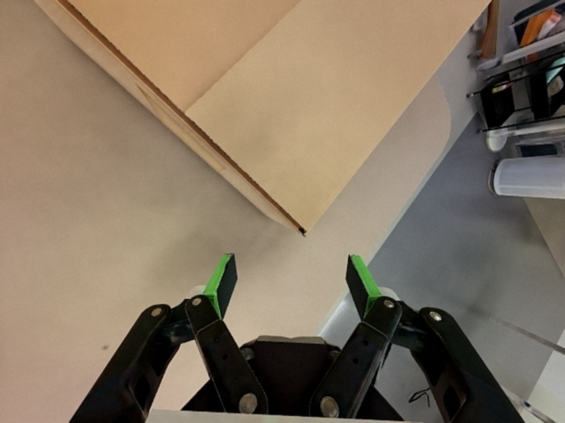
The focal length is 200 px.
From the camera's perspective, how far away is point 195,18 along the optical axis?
115mm

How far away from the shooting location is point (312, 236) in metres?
0.296

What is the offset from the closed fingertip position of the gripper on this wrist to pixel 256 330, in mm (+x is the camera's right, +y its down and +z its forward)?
(-44, 132, 121)

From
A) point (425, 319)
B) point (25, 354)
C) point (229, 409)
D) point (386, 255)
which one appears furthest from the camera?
point (386, 255)

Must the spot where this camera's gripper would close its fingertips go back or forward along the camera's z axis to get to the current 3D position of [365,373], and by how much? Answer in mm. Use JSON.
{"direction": "back", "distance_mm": 91}

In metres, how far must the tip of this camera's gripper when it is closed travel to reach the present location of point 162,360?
0.099

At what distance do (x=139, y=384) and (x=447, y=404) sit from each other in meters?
0.127

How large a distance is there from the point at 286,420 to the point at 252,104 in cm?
14.8

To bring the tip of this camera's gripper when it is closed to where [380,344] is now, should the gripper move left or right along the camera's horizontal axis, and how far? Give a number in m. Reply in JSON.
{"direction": "right", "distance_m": 0.032}

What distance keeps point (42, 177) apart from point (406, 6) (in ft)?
1.169

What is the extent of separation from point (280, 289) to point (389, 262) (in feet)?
5.559

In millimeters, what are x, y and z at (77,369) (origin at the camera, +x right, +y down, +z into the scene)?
(-216, 167, 209)

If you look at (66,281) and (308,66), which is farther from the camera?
(66,281)

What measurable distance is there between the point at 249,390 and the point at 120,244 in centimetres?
21.3

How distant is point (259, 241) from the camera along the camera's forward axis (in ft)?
0.870

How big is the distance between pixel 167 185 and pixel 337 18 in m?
0.214

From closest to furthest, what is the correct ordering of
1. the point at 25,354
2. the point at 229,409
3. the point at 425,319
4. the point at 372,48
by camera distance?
the point at 229,409 < the point at 425,319 < the point at 372,48 < the point at 25,354

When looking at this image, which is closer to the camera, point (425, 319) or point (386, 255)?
point (425, 319)

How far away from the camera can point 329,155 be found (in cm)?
16.3

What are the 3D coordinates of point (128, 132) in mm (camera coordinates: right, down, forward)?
(-153, -78, 197)

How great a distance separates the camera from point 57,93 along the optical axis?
0.574ft

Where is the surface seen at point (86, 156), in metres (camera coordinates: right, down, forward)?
(-0.185, -0.052, 0.188)

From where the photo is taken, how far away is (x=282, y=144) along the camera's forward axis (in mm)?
145

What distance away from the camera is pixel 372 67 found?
168 mm

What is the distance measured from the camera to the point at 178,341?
0.348 feet

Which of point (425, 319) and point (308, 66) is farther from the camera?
point (308, 66)

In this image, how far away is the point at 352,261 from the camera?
13.6 centimetres
